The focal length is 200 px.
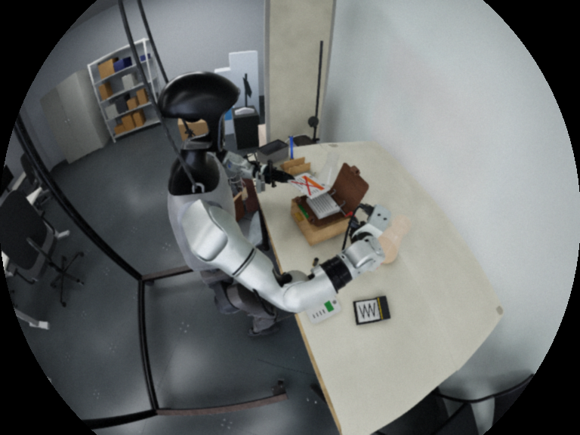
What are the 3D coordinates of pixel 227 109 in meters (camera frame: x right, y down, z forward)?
(-0.094, -0.163, 0.262)

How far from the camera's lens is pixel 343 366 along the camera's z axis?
0.397 meters

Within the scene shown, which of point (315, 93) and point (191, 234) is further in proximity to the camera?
point (315, 93)

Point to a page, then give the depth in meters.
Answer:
(315, 188), 0.619 meters

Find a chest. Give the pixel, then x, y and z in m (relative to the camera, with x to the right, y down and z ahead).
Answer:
(307,231), at (0.054, 0.042, 0.605)

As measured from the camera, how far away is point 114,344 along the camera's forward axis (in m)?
0.868

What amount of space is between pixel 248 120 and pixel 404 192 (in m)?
1.936

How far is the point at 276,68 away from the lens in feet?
3.056

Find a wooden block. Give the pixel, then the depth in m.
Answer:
[303,167], 0.845 m

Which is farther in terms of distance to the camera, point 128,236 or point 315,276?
point 128,236

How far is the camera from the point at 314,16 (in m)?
0.709

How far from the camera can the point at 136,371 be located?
791mm

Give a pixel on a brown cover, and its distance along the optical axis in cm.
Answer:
(329,201), 61.8 cm

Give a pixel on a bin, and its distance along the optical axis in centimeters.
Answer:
[274,152], 85.4 centimeters

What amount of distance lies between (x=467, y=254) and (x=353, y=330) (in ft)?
2.026

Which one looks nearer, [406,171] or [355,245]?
[355,245]

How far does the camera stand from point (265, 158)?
0.850 metres

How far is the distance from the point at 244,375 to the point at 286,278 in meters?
1.051

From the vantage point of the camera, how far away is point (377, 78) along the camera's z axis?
0.903 metres

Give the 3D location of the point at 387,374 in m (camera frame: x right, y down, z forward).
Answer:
(0.257, 0.415, 0.372)

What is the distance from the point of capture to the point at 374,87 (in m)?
0.962

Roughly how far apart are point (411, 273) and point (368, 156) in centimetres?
66.3
